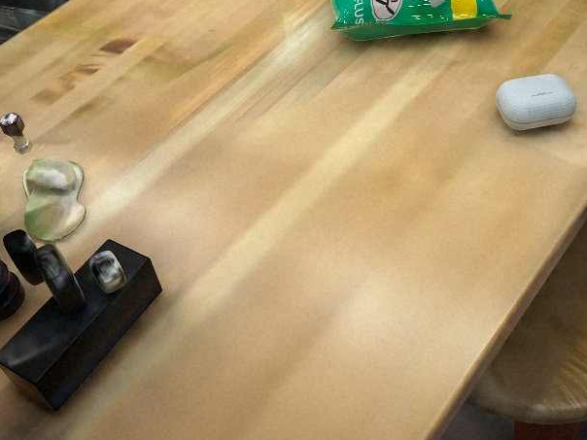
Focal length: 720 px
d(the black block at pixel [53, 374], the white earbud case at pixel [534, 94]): 17.1 inches.
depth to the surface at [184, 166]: 24.8 inches.
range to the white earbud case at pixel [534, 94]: 23.8 inches.
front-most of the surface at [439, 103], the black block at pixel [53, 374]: The black block at pixel [53, 374].
